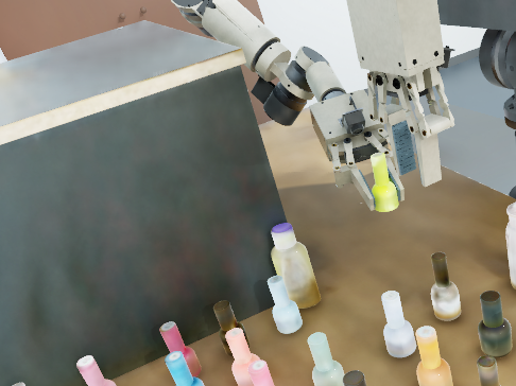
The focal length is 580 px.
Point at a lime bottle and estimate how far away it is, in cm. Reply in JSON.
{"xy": [388, 202], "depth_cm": 69.6}
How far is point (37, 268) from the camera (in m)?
0.59
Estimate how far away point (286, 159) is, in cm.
116.5
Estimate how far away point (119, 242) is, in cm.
61.2
